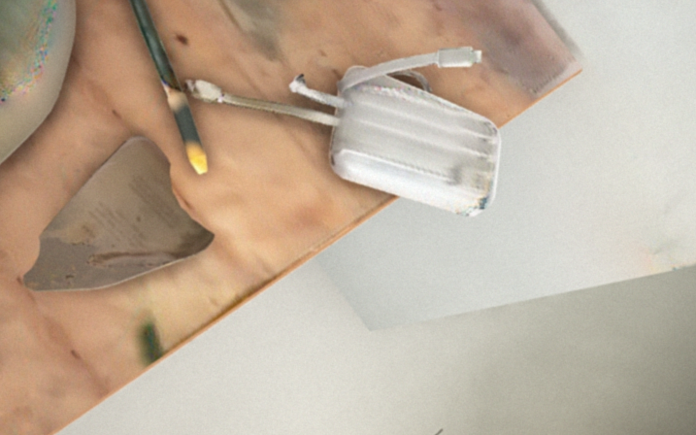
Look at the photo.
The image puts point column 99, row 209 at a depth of 348 millimetres.
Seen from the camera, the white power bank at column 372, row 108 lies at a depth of 388 millimetres.
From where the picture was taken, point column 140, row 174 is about 359 millimetres away.
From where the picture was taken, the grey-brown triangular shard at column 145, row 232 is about 352 millimetres away.
